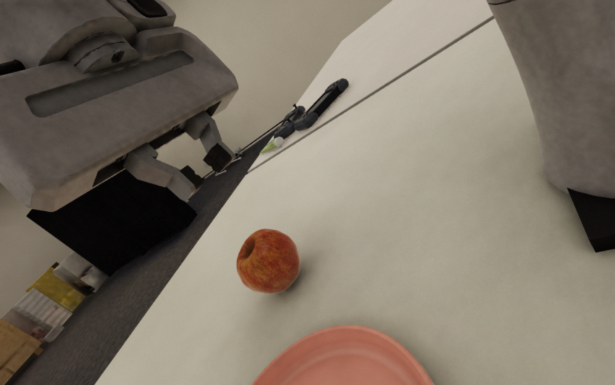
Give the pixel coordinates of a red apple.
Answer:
[263, 248]

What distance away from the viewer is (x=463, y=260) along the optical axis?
0.875 feet

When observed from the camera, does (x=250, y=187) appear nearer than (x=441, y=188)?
No

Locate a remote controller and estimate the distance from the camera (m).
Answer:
[318,108], 0.951 m

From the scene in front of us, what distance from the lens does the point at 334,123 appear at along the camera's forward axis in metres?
0.812

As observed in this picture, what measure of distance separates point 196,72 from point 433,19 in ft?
2.738

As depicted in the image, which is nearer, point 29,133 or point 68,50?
point 29,133

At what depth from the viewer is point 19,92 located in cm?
19.4

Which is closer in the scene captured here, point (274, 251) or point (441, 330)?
point (441, 330)

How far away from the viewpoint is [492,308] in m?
0.224

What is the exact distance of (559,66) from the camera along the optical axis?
0.619 feet

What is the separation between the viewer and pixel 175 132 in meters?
0.285

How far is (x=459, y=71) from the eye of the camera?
54.2cm

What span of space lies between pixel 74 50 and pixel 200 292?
0.455m

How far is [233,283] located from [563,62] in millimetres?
477

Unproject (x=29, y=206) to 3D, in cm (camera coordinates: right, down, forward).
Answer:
(-15.9, 0.8, 19.3)

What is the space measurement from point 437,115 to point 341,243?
0.775 ft

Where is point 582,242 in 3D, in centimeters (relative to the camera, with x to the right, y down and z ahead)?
(17.6, 3.2, 21.6)

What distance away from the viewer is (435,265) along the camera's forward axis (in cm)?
28.2
